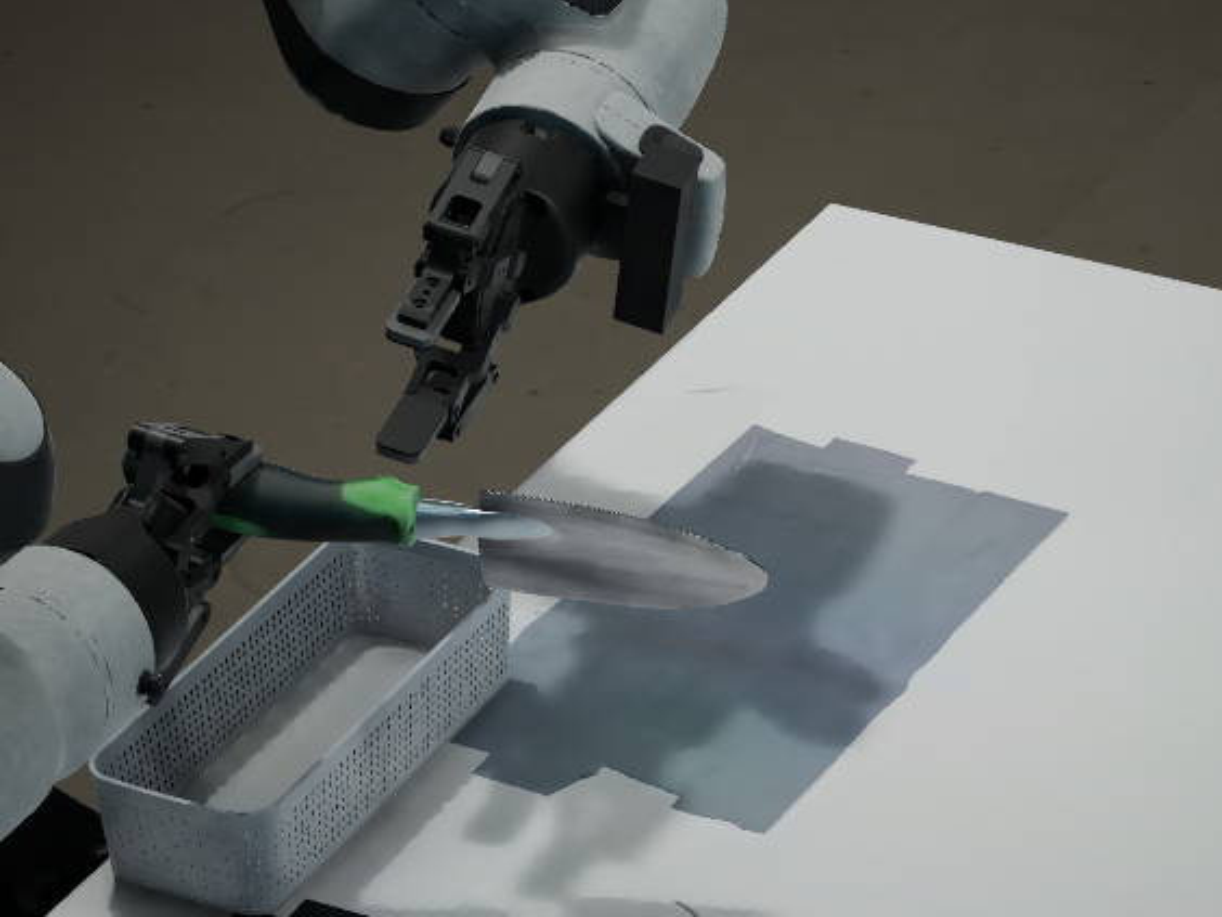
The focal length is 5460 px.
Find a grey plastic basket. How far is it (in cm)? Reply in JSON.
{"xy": [235, 811], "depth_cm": 242.8}
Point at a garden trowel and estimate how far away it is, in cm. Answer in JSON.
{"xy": [603, 562], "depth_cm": 243.0}
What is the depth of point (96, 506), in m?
4.282
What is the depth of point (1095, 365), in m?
2.881
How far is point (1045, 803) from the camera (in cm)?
252.3
